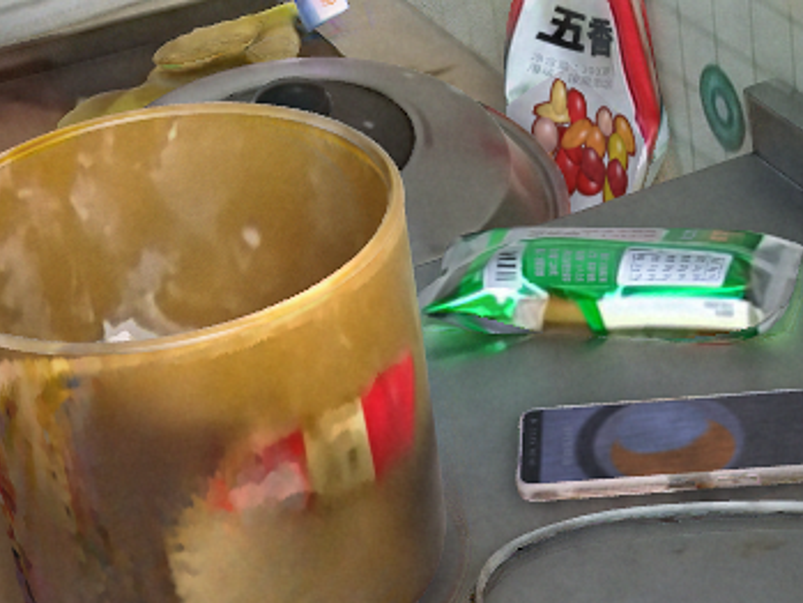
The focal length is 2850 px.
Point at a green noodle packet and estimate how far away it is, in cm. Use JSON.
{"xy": [709, 263], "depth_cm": 162.6}
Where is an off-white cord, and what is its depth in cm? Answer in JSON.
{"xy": [781, 509], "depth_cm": 146.5}
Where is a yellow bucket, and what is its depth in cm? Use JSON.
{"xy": [277, 355], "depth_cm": 128.6}
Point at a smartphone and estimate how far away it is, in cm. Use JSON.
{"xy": [790, 420], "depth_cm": 152.3}
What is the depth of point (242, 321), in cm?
126.9
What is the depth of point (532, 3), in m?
2.071
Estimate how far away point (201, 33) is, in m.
2.153
